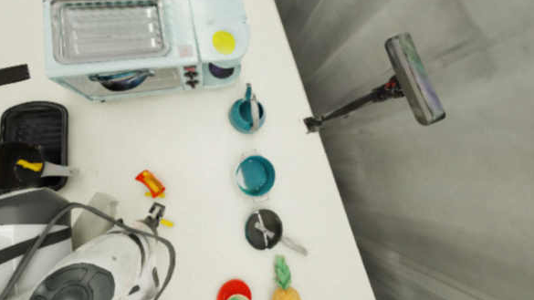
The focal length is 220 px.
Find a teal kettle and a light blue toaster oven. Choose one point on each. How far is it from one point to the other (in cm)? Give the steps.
Teal kettle: pixel (242, 110), depth ~ 73.2 cm
Light blue toaster oven: pixel (200, 59), depth ~ 53.6 cm
Offset across the image ~ 14.3 cm
Depth offset = 73.2 - 53.6 = 19.6 cm
Distance = sqrt(offset across the image**2 + depth offset**2) = sqrt(14.3**2 + 19.6**2) = 24.3 cm
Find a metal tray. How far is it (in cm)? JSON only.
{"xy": [119, 21], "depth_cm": 51.2}
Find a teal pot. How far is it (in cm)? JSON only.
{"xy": [260, 179], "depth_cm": 69.8}
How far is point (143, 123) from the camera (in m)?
0.667
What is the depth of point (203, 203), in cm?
65.3
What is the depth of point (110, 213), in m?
0.388
